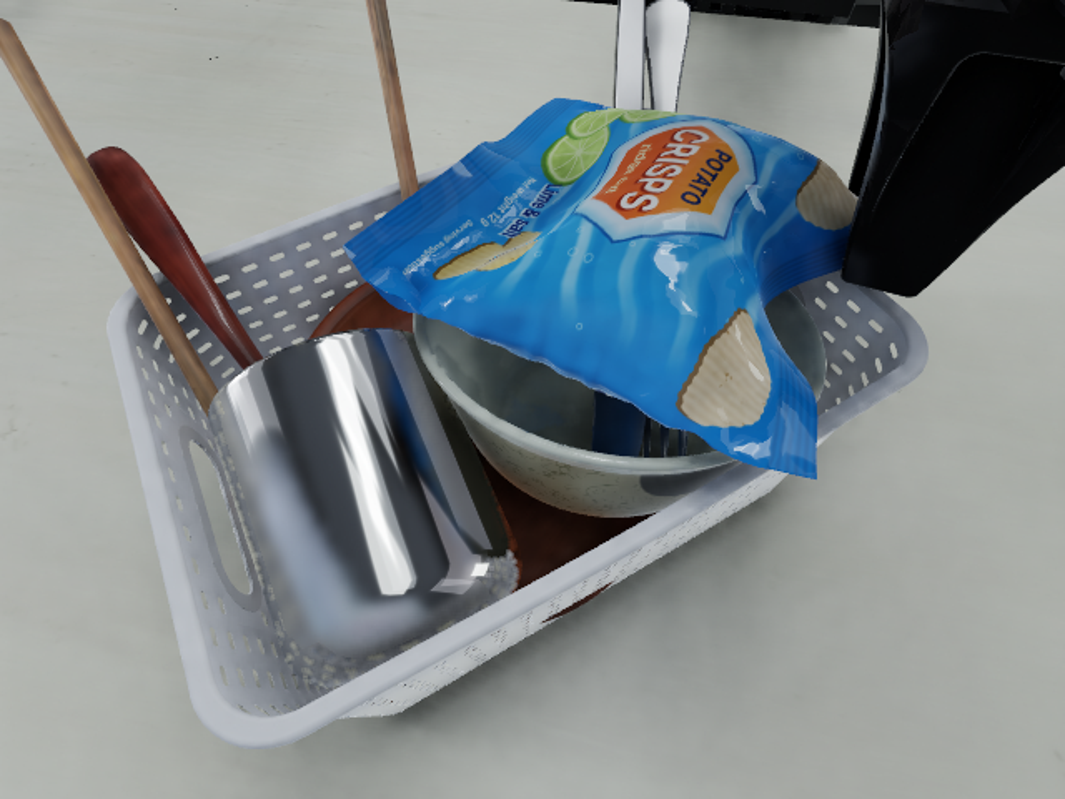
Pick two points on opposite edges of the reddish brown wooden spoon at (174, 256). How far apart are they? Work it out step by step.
Physical span ≈ 1.2 cm
Opposite edges: (158, 268), (192, 245)
Span in the image = √((192 - 158)² + (268 - 245)²) = 41 px
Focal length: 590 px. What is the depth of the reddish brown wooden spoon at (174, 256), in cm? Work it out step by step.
Distance = focal length × physical span / span in the image = 590 × 1.2 / 41 = 17.3 cm
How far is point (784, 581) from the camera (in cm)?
22.6
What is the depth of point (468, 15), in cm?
45.5
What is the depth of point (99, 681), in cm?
20.8
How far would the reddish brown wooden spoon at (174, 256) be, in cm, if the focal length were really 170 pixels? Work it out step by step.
Distance = focal length × physical span / span in the image = 170 × 1.2 / 41 = 5.0 cm
